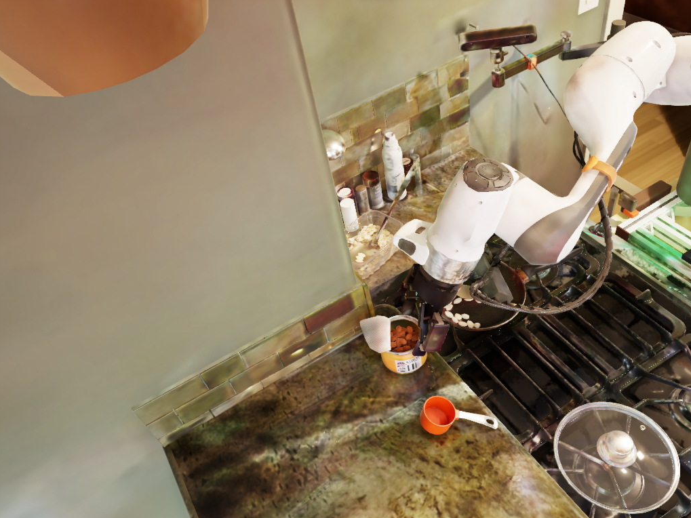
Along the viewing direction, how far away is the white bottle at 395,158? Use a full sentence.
Relative to the camera, the white bottle at 395,158 sits at a depth of 148.7 cm.
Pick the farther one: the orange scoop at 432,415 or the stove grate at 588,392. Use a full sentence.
From the camera's viewpoint, the farther of the orange scoop at 432,415 and the stove grate at 588,392 is the stove grate.
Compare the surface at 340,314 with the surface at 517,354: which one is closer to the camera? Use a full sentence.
Comparing the surface at 340,314 with the surface at 517,354, the nearer to the camera is the surface at 340,314.
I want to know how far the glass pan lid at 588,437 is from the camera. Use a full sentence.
The z-distance from the camera to the glass pan lid at 588,437 is 96.6 cm.
